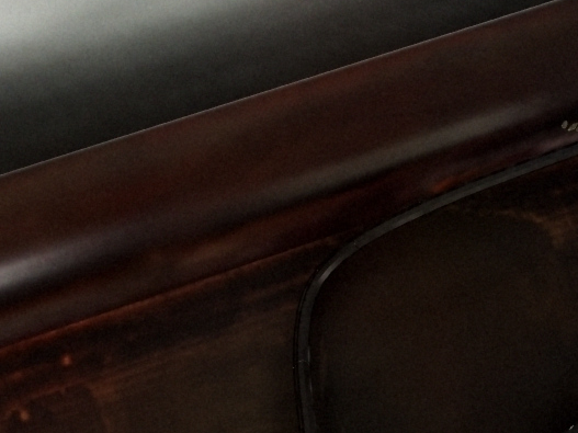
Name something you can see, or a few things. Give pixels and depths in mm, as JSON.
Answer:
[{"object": "black cord", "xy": [410, 213], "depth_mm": 197}]

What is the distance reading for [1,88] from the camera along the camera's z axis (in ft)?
0.797

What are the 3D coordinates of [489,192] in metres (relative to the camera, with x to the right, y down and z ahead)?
(0.045, -0.005, 0.220)

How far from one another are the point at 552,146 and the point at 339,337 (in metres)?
0.062

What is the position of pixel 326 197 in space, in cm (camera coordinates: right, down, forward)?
(0.8, -0.4, 20.3)

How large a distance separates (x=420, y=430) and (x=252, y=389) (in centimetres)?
3.5

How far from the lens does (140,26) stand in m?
0.239

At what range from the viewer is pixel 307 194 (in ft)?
0.662

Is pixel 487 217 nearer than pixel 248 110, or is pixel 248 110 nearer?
pixel 248 110

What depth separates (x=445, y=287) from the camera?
21.2 cm

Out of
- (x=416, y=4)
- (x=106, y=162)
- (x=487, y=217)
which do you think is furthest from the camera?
(x=416, y=4)

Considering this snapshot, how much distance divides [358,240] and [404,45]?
0.112 meters

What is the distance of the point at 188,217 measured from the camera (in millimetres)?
197

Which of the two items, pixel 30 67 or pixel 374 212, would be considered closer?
pixel 374 212

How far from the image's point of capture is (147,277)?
202mm

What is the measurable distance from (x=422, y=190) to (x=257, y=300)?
4.2cm

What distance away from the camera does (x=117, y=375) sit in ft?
0.674

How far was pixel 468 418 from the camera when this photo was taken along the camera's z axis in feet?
0.664
